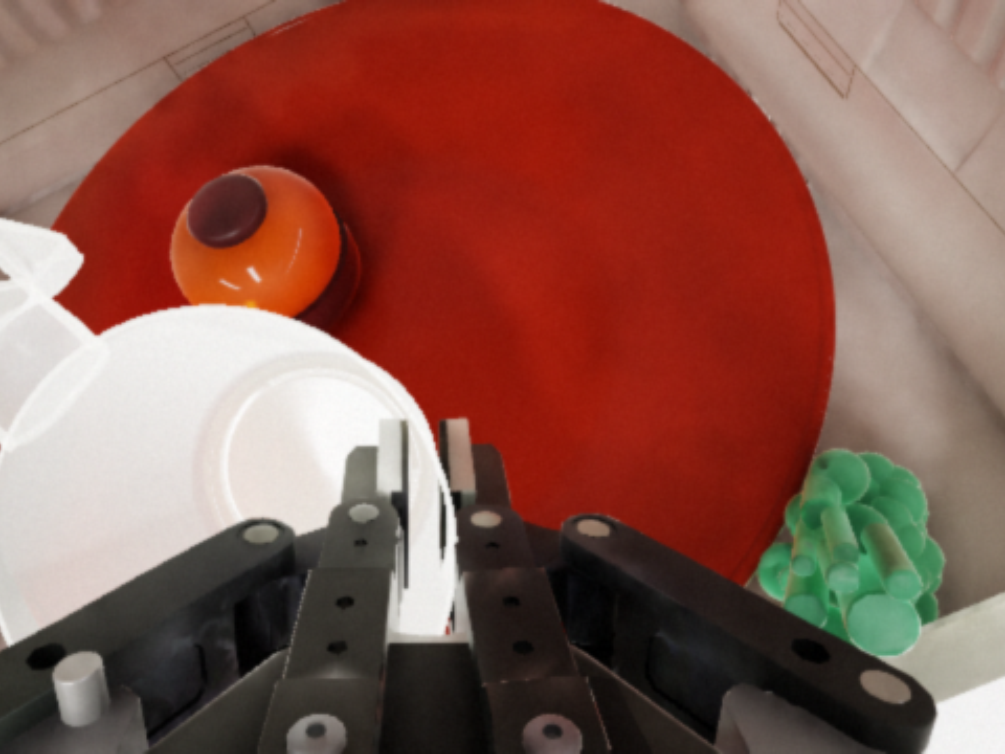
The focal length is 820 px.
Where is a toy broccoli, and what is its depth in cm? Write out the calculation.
Position in the image: (874, 505)
Edge pixels: (785, 507), (937, 586)
Apparent size = √((937 − 785)² + (586 − 507)²) = 171 px
True size ≈ 4.0 cm
Distance from the camera = focal length × true size / apparent size = 820 × 4.0 / 171 = 19.2 cm
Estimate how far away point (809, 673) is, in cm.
10.5
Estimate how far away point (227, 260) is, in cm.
24.3
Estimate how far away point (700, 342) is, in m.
0.224
